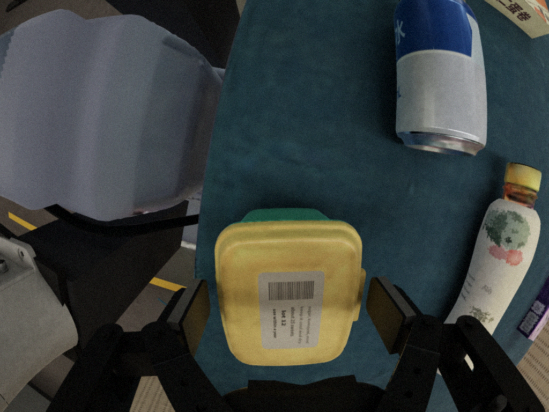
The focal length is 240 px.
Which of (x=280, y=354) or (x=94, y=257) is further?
(x=94, y=257)

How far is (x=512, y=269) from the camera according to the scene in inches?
4.86

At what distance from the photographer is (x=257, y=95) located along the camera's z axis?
0.154 m

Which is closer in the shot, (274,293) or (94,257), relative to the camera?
(274,293)

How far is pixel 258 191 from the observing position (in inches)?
6.66

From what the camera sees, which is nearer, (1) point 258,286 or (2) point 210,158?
(1) point 258,286

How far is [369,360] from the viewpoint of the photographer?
0.694 ft

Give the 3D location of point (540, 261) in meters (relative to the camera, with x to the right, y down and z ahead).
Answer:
(0.402, 0.084, 0.194)

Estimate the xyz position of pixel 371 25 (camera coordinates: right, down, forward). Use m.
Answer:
(0.075, -0.141, 0.140)

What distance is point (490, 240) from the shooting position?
0.145 m

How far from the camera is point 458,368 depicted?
0.061 m

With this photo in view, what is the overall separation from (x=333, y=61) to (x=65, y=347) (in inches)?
16.17

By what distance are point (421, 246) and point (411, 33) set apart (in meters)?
0.166

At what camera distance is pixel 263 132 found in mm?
160

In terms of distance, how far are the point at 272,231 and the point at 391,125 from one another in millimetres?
126

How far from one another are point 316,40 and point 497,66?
0.202 metres

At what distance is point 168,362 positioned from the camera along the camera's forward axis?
0.053 meters
